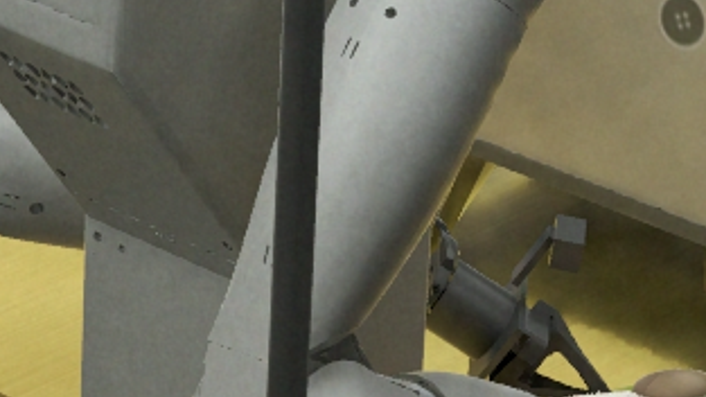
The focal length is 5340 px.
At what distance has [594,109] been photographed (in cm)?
413.2

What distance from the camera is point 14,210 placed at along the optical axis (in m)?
3.793

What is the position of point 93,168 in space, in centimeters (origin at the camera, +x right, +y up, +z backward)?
(-17.0, 2.0, -350.4)

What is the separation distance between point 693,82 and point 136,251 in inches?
24.83

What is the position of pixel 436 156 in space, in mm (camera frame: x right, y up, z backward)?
(51, 25, -3251)

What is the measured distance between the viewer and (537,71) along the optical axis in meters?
4.157

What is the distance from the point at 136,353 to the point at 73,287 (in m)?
0.626

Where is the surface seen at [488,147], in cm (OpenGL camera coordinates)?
(10.7, 4.0, -421.4)

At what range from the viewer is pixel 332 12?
3289 millimetres

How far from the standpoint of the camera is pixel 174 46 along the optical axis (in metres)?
3.334

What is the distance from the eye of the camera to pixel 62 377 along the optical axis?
4107 mm

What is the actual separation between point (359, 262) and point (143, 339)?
16.02 inches

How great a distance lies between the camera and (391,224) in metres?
3.243

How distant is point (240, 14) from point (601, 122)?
2.640 ft

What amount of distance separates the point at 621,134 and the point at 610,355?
0.597 feet

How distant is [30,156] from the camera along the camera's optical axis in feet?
12.412

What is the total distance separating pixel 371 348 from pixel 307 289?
1.336 m

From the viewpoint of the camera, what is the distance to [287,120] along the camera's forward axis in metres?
2.233
